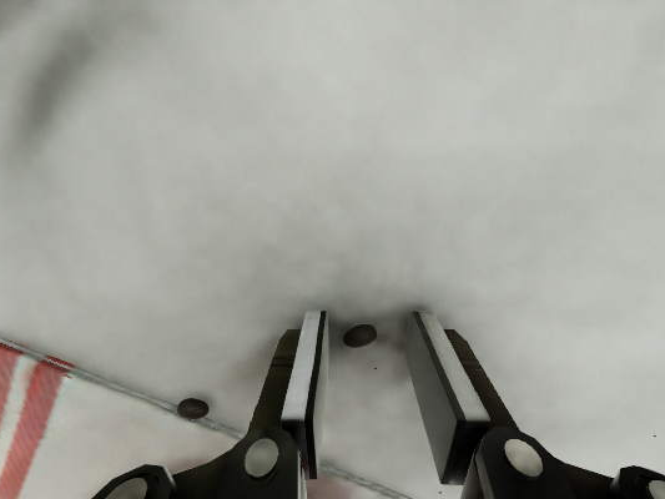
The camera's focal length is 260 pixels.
The picture puts the coffee bean at pixel (x=366, y=333) at a depth of 8.2 cm.
The surface at (x=573, y=368) is at a depth of 8.9 cm.
In this photo, of the surface at (x=376, y=498) and the surface at (x=544, y=358), the more distant one is the surface at (x=376, y=498).
Looking through the camera, the surface at (x=152, y=378) is about 10.1 cm away.
A straight line from the surface at (x=623, y=416) to the coffee bean at pixel (x=366, y=333) would be 11.5 cm long.
